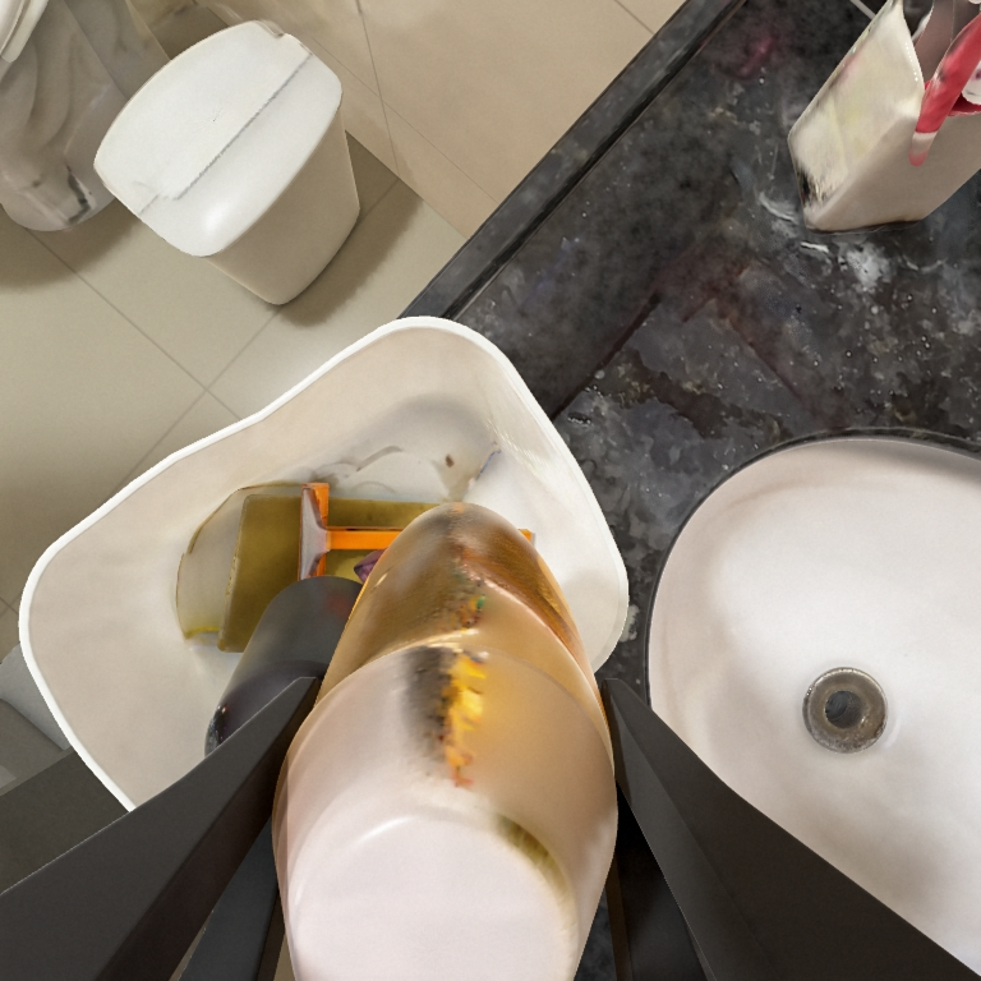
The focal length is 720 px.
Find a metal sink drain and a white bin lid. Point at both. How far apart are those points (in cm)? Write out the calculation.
Metal sink drain: pixel (839, 726), depth ≈ 50.7 cm
White bin lid: pixel (250, 139), depth ≈ 89.6 cm
Difference across the image ≈ 80.8 cm
Depth difference = 89.6 - 50.7 = 38.9 cm
Distance = sqrt(difference across the image^2 + depth difference^2) = sqrt(80.8^2 + 38.9^2) = 89.7 cm
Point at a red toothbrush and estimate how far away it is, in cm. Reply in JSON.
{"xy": [967, 59], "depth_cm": 22.5}
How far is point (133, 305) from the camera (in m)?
1.229
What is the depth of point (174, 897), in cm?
6.3
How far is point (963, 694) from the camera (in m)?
0.492
